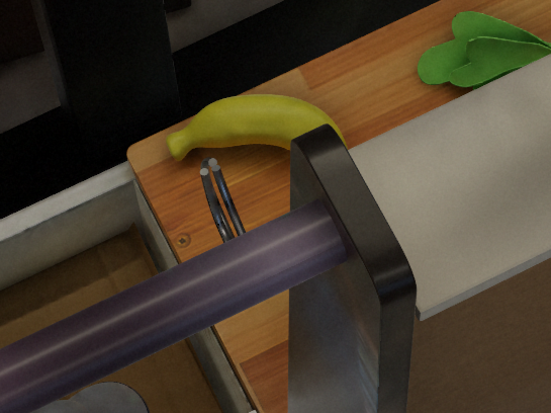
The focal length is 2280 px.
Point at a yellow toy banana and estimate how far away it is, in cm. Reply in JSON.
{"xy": [219, 126], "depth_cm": 120.0}
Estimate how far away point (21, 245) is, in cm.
123.8
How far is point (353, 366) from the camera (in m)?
0.769
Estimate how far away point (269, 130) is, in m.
1.198
